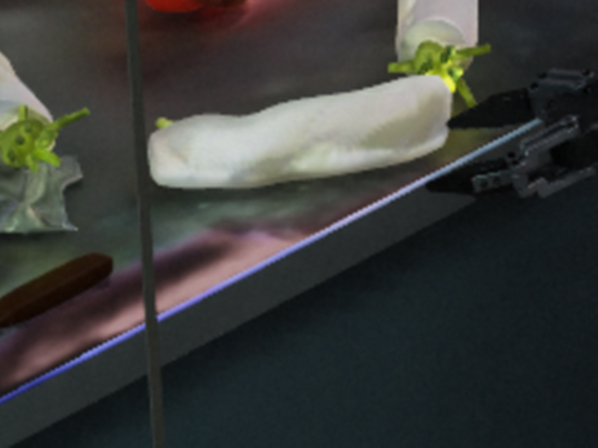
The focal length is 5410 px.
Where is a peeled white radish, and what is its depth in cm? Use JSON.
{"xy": [406, 133], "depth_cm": 407.0}
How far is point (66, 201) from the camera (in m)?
4.08
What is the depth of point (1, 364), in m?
3.85
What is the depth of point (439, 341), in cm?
417.9
